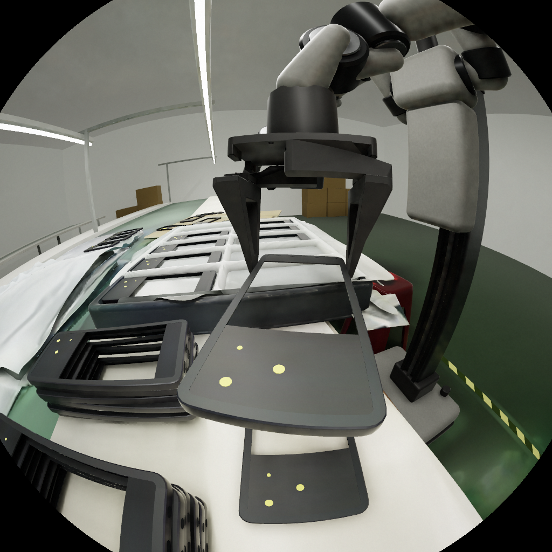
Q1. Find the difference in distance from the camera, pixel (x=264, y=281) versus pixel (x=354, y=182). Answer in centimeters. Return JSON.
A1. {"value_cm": 13.8}

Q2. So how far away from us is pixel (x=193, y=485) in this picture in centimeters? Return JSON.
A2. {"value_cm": 8.9}

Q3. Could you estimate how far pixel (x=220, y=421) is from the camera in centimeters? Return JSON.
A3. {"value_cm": 6.2}

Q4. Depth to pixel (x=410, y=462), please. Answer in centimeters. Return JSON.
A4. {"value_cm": 9.2}

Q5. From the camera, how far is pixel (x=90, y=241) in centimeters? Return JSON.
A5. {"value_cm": 90.0}

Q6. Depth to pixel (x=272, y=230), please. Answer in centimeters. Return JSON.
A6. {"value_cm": 58.2}

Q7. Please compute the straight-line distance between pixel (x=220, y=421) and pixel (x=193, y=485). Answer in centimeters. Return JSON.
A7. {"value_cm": 9.5}

